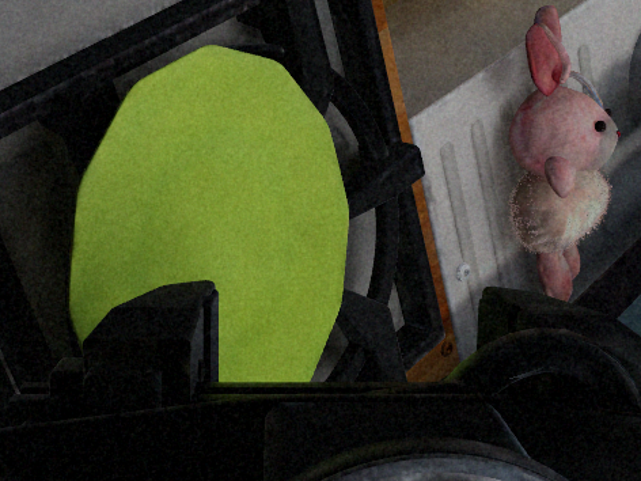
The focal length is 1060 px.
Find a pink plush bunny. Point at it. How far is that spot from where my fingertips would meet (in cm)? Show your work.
Where the fingertips would meet: at (343, 350), depth ≈ 19.8 cm
Pink plush bunny: at (561, 173), depth ≈ 36.4 cm
Forward = object depth - fingertip depth = 36.4 - 19.8 = 16.6 cm
Right of the fingertips ≈ 8.6 cm
Down from the fingertips ≈ -4.2 cm
Distance = √(forward² + right² + down²) = √(16.6² + 8.6² + (-4.2)²) = 19.2 cm
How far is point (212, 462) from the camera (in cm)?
13.1
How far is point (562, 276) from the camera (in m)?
0.403
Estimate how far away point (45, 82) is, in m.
0.235
